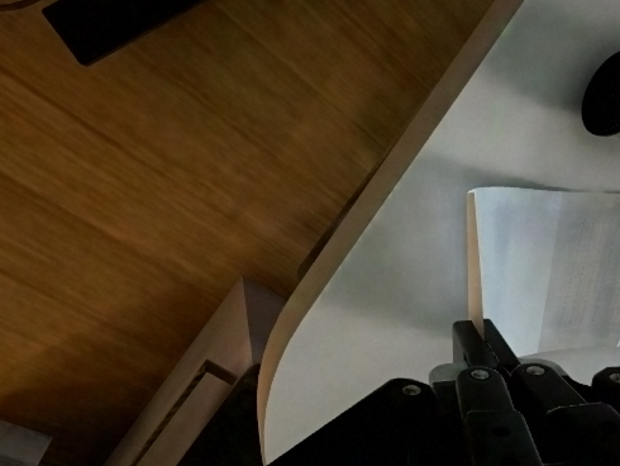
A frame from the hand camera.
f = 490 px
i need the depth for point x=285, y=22 Roughly 855 millimetres.
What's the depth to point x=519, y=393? Roughly 109 millimetres.
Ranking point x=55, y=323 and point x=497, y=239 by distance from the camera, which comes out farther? Point x=55, y=323.
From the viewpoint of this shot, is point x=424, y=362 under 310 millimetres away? Yes.
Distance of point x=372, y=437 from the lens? Roughly 97 millimetres.
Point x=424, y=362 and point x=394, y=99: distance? Roughly 767 millimetres.
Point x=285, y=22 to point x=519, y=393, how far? Roughly 844 millimetres.
